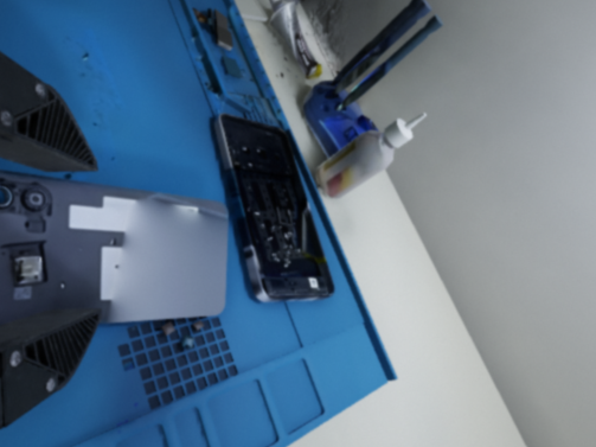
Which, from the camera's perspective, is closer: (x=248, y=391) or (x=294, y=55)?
(x=248, y=391)

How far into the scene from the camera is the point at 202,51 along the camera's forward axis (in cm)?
34.4

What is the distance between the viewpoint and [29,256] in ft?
0.50

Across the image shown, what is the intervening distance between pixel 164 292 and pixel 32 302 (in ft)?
0.22

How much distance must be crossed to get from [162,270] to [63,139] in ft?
0.30

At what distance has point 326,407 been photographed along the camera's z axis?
0.26 m

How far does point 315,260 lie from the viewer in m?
0.32

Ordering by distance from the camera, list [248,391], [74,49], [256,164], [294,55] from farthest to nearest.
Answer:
[294,55], [256,164], [74,49], [248,391]

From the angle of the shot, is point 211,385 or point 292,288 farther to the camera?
point 292,288

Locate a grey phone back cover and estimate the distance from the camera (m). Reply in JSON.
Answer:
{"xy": [126, 264], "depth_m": 0.188}

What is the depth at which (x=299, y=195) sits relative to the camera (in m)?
0.34

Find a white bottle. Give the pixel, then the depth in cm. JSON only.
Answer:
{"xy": [360, 163], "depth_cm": 35.3}

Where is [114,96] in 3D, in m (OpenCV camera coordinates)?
(-0.134, -0.089, 0.259)

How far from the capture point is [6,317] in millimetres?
145

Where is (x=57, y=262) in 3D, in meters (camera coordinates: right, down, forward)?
(-0.118, 0.019, 0.163)

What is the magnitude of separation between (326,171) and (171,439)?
0.27 m

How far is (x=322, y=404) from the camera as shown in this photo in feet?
0.85

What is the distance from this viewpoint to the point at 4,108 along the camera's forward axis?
105 mm

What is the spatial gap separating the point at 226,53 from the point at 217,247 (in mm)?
229
